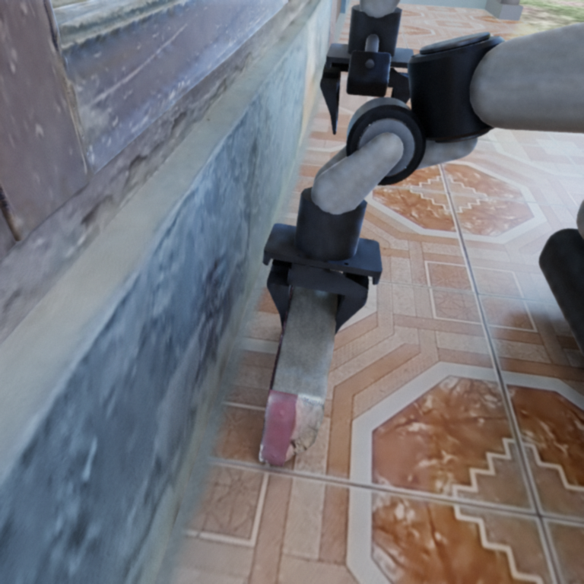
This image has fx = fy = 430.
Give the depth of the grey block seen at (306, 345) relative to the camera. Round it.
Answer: Approximately 37 centimetres.
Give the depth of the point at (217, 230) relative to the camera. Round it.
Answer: Approximately 39 centimetres.
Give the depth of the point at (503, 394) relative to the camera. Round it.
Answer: Approximately 47 centimetres.
